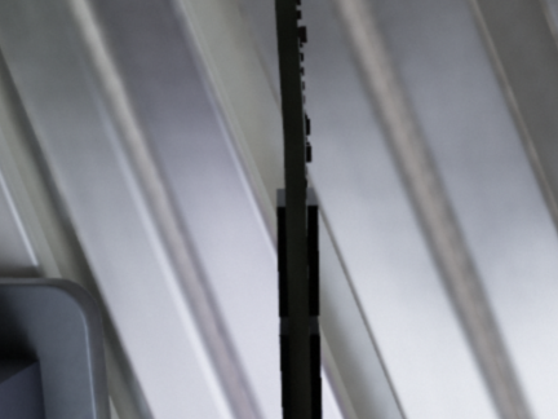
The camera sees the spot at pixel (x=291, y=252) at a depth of 66 millimetres.
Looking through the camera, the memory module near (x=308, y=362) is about 68 millimetres away.
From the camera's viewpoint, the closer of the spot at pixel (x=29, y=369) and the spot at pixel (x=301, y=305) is the spot at pixel (x=301, y=305).
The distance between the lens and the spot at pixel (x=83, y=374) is 154 millimetres.
